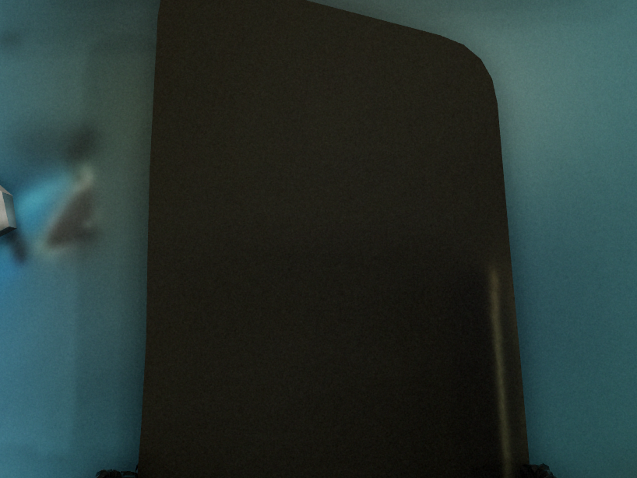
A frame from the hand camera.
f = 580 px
Q: What is the depth value of the black phone screen at (368, 321)?
A: around 8.9 cm
Q: Looking at this photo, what's the depth of point (131, 350)?
A: around 10.8 cm
Q: From the black phone screen at (368, 321), how far is point (276, 325)?
A: around 1.4 cm
Q: How much distance lies between point (312, 397) and point (236, 356), point to point?
A: around 1.3 cm
Q: Quick one: depth of point (312, 397)?
A: around 8.9 cm
Q: Can you tell how far point (142, 349) is from the camera?
A: around 10.8 cm
Q: How much distance separates the camera from point (276, 325)?
A: around 9.0 cm
Q: What's the distance to point (422, 229) from the camera position?
A: around 9.0 cm
